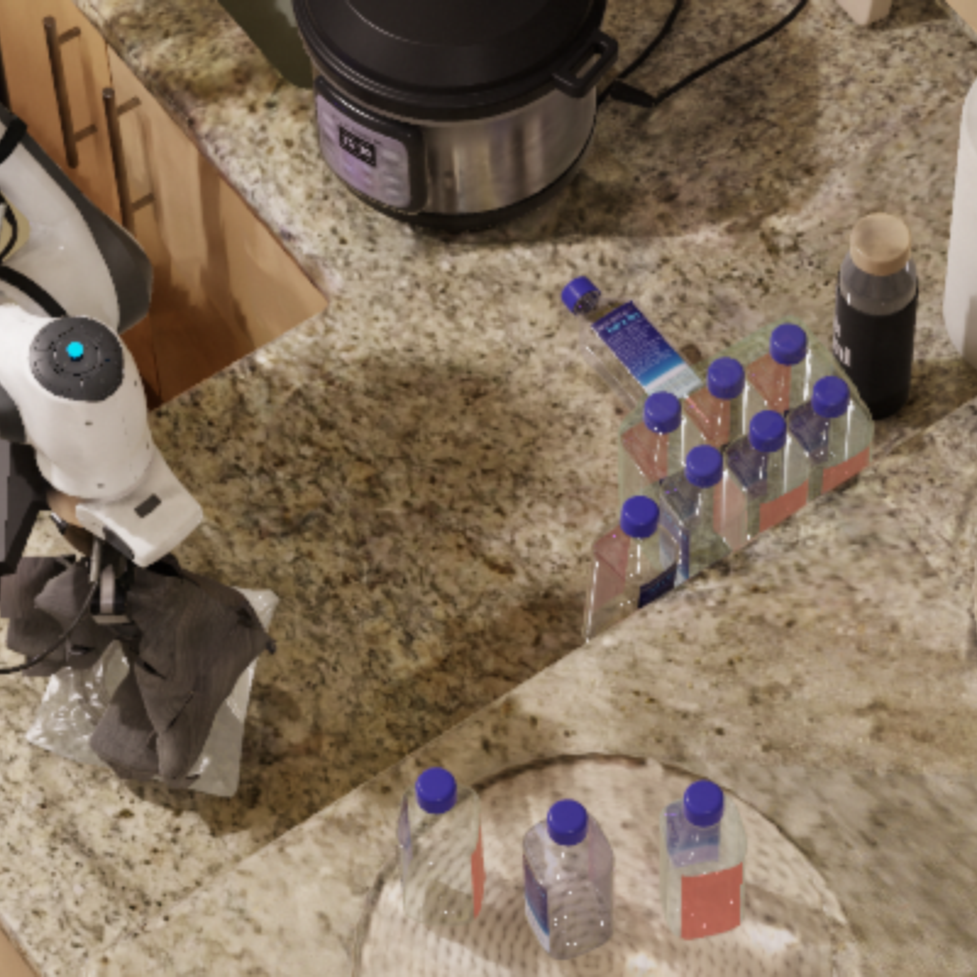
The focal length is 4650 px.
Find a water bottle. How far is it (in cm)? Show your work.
Position in the image: (555, 870)
Opposite edges: (525, 888), (615, 883)
Apparent span = √((615 - 525)² + (888 - 883)²) = 90 px
Physical span ≈ 7.0 cm
Distance = focal length · physical span / apparent span = 4650 · 7.0 / 90 = 361.7 cm
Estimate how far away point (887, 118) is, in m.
4.174
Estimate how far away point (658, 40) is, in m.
4.204
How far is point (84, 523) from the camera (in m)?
3.510
